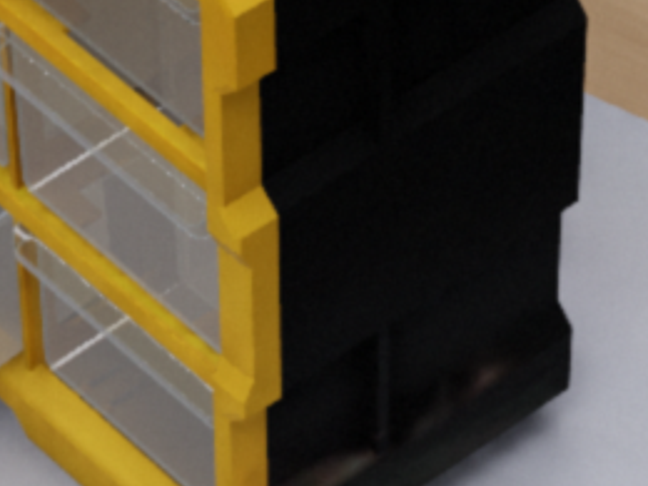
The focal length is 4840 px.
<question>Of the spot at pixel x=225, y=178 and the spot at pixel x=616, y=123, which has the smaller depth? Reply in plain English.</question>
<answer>The closer one is the spot at pixel x=225, y=178.</answer>
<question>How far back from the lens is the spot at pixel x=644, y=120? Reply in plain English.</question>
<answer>Maybe 1.89 metres.</answer>
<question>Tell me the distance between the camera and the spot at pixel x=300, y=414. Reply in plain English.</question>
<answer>1.67 metres.</answer>
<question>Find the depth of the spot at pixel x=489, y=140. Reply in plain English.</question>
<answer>Roughly 1.64 metres from the viewpoint.</answer>
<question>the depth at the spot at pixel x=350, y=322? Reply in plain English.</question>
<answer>The depth is 1.64 metres.</answer>
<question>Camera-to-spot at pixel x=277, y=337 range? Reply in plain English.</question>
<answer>It's 1.62 metres away.</answer>
